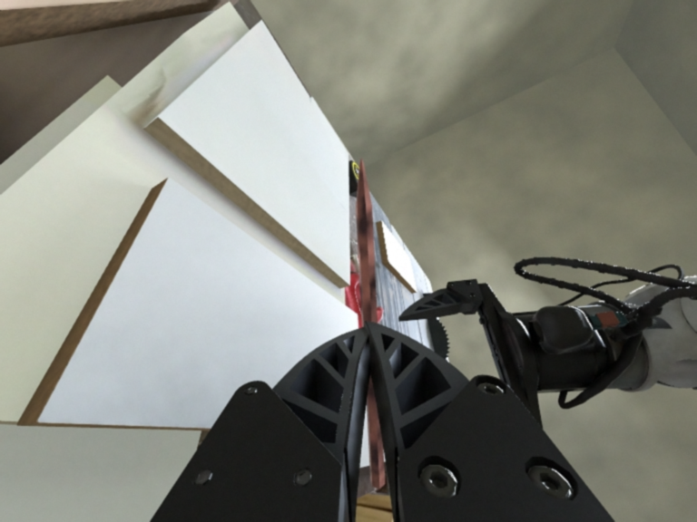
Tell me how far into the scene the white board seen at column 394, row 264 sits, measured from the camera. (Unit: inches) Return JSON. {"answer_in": 26.6}
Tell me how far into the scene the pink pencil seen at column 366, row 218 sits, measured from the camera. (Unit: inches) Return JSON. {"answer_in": 4.3}
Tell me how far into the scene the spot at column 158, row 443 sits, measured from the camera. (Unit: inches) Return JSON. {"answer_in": 5.6}
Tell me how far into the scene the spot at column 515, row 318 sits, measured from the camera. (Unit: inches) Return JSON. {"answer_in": 10.1}
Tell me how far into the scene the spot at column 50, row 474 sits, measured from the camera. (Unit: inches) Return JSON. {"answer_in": 4.2}
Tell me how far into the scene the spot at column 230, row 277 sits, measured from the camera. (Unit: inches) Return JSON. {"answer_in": 6.8}
